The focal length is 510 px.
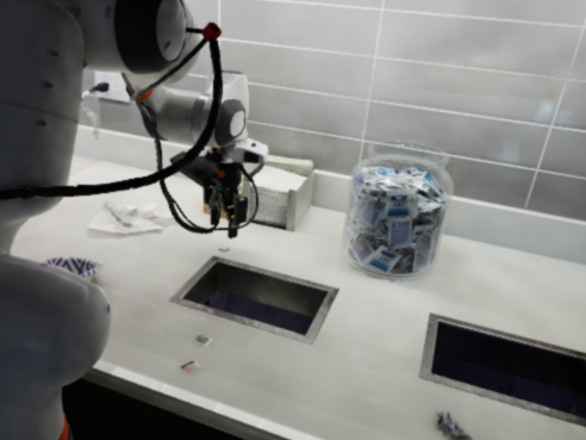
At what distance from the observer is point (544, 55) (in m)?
1.091

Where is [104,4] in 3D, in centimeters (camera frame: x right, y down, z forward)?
(-18.8, -21.5, 49.9)

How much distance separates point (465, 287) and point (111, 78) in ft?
3.625

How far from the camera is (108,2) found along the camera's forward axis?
19.63 inches

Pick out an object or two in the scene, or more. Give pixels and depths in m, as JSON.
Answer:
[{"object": "crumpled white paper", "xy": [144, 216], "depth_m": 1.226}, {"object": "metal napkin holder", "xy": [301, 196], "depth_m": 1.269}]

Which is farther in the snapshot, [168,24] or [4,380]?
[168,24]

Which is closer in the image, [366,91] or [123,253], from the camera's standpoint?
[123,253]

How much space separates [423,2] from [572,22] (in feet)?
0.963

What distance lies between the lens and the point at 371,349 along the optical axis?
904mm

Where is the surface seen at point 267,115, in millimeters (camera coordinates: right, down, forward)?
(-69, -278, 1354)

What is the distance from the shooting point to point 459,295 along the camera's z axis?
3.541 ft

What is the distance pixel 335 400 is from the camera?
794 mm

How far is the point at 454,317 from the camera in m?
1.008

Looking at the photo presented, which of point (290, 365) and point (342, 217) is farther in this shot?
point (342, 217)

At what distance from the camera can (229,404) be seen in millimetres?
765

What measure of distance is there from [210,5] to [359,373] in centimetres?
95.3

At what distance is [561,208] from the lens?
1.215 meters

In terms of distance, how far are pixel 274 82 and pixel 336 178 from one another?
0.962 ft
